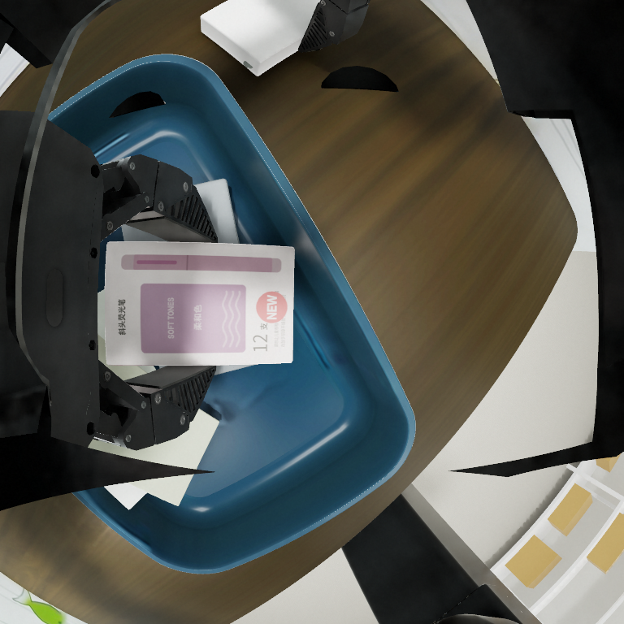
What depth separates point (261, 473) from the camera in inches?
10.40

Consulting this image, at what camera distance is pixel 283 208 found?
0.606 feet

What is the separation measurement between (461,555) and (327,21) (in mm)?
644

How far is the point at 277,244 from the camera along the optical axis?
22.9 centimetres

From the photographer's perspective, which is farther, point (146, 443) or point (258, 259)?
point (258, 259)

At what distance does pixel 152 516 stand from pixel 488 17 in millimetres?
324

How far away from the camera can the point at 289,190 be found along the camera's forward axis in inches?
6.71

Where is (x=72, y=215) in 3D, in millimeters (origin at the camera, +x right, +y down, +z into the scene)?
(-58, -23, 60)

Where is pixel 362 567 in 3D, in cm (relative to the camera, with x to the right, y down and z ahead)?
(8.1, 40.6, 39.0)

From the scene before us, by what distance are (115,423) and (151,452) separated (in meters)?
0.112

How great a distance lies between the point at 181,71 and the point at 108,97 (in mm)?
51

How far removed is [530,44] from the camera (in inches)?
0.52

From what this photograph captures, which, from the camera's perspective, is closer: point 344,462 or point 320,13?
point 320,13

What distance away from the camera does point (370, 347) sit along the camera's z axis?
199mm

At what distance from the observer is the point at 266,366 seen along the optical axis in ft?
0.821

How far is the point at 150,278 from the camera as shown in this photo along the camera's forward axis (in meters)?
0.172

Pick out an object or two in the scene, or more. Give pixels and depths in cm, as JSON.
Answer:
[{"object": "pink highlighter set box", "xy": [192, 311], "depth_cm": 18.2}]

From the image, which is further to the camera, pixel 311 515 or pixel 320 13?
pixel 311 515
